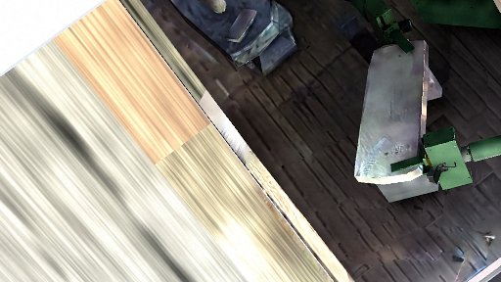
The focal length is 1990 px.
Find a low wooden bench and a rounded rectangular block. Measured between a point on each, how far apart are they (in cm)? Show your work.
Low wooden bench: at (406, 77), depth ≈ 465.1 cm
Rounded rectangular block: at (237, 36), depth ≈ 509.3 cm
Offset in the image plane ≈ 41.6 cm
Depth offset = 509.3 - 465.1 = 44.2 cm
Total distance = sqrt(offset in the image plane^2 + depth offset^2) = sqrt(41.6^2 + 44.2^2) = 60.7 cm
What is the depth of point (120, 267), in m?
3.985
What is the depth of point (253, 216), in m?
4.010
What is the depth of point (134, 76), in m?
3.694
